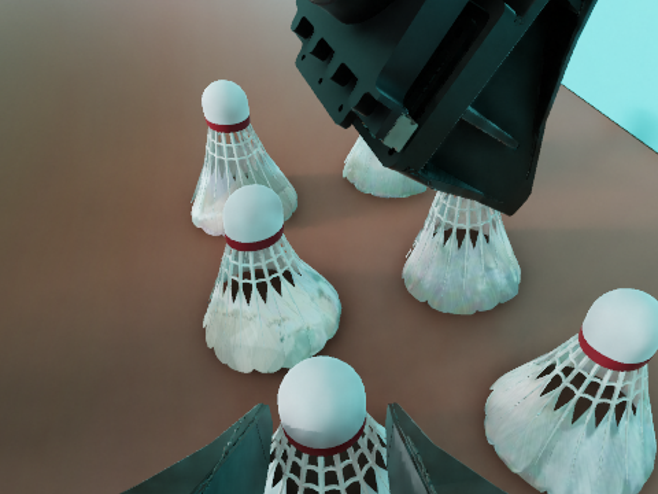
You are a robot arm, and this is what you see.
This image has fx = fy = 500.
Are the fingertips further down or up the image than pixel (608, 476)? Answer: The fingertips are further up in the image.
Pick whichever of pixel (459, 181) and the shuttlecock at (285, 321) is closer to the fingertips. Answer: The shuttlecock at (285, 321) sits closer.
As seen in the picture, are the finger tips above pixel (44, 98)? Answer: No.
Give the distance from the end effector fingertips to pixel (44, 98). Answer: I estimate 39.5 centimetres.
